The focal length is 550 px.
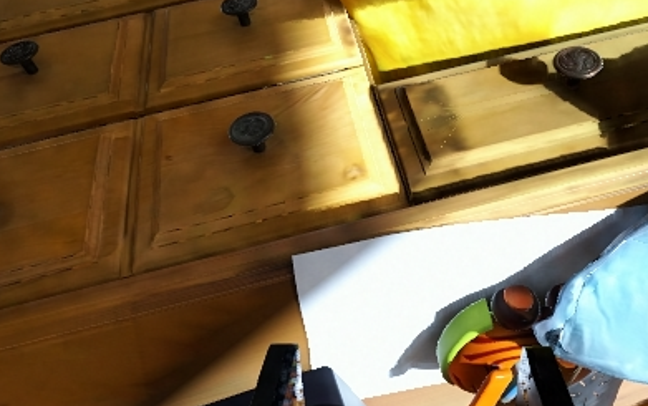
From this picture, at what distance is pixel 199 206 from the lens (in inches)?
14.53

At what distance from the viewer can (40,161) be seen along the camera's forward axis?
43.0 centimetres

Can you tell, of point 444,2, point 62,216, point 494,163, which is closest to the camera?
point 494,163

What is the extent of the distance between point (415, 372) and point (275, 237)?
175 mm

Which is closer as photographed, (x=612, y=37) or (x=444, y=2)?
(x=612, y=37)

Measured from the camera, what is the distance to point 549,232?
1.033 feet

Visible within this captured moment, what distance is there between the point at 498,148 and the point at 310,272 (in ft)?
0.475

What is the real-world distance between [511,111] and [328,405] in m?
0.234

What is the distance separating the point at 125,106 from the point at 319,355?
0.827 ft

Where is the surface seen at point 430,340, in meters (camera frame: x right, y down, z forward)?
(0.079, 0.101, 0.396)

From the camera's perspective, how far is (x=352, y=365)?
0.404 meters

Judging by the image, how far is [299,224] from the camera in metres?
0.351

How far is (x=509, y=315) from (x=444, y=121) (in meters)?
0.135

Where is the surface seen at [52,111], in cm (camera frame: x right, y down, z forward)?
(-21.3, -7.2, 47.4)

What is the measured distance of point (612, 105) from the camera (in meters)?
0.344

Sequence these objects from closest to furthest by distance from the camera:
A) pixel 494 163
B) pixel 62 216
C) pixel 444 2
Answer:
1. pixel 494 163
2. pixel 62 216
3. pixel 444 2

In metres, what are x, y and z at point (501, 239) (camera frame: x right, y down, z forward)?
(0.105, 0.021, 0.312)

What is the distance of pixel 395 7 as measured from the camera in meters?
0.485

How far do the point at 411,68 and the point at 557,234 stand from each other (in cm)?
27.9

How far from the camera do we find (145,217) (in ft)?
1.249

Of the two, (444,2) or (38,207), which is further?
(444,2)

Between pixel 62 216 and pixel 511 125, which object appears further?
pixel 62 216

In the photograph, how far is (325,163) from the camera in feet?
1.217
